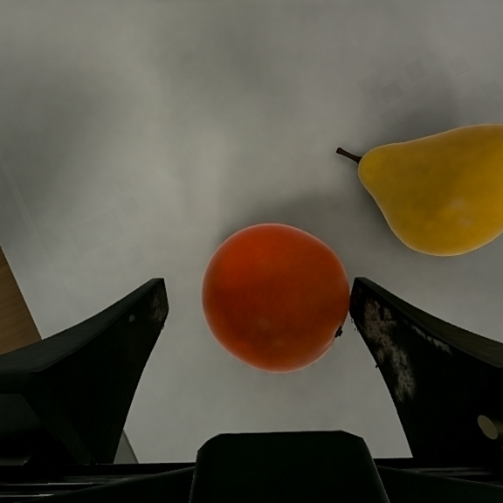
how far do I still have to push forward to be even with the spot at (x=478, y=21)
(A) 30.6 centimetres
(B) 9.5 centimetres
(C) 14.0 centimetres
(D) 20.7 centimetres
C
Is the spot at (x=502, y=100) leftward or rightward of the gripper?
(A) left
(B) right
B
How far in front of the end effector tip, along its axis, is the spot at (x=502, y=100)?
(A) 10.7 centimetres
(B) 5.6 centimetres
A
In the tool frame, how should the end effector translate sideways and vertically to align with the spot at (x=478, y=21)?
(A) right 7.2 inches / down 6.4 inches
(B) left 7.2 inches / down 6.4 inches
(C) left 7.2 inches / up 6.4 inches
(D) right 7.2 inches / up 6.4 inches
D
